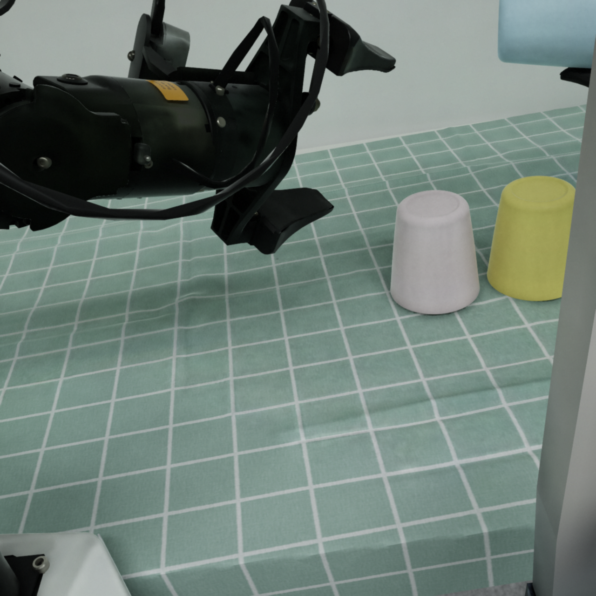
What's the depth of the pink cup located at <428, 241> in this frame? Measure in cm. Leave out the unit. 51.6
The pink cup located at <428, 241> to the surface at <391, 293>, how far? Measure in cm. Leave out the unit. 7.3
Quick one: depth of the surface at <181, 377>? Measure in cm. Leave out the unit. 52.7
From the camera's point of view, is the surface at <519, 378> more than 85 cm away? Return a boolean. False
